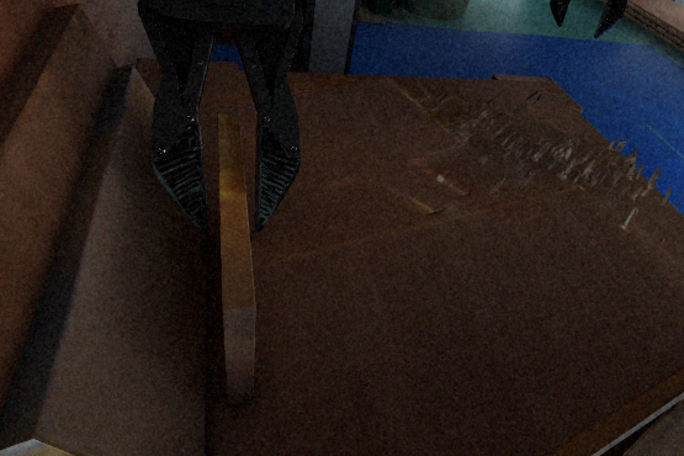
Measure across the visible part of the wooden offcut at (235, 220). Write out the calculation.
Real span ≈ 19.4 cm
Edges: (233, 112), (241, 403)
Span in the image = √((241 - 233)² + (403 - 112)²) = 291 px
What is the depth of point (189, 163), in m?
0.26
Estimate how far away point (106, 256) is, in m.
0.22
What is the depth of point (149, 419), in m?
0.22
